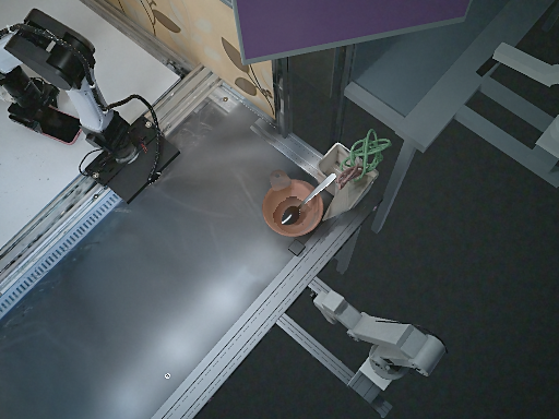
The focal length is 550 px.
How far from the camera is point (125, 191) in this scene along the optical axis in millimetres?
1327

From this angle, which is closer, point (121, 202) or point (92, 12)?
point (121, 202)

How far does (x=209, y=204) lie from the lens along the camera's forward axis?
4.346ft

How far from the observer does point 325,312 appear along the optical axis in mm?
1078

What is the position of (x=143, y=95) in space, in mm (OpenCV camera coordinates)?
(-354, -297, 1441)

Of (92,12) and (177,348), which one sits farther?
(92,12)

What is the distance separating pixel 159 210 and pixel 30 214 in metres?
0.32

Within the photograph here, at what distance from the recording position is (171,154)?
53.44 inches

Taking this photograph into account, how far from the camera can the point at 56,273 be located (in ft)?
4.19

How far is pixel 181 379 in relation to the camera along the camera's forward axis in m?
1.19

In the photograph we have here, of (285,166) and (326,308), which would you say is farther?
(285,166)

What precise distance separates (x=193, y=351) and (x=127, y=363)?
0.15 m

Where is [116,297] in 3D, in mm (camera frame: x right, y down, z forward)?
(-369, 199, 1253)

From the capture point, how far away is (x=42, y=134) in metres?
1.41

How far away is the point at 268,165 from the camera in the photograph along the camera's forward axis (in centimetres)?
135.6

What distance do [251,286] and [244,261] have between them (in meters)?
0.06

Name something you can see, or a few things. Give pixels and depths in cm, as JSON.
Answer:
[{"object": "spoon", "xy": [293, 215], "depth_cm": 128.9}, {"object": "reddish-brown cord", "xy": [342, 176], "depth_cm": 112.7}, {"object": "green cord", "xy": [365, 160], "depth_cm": 116.4}, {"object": "orange bowl", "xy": [273, 211], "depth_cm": 129.6}]

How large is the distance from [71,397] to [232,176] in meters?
0.61
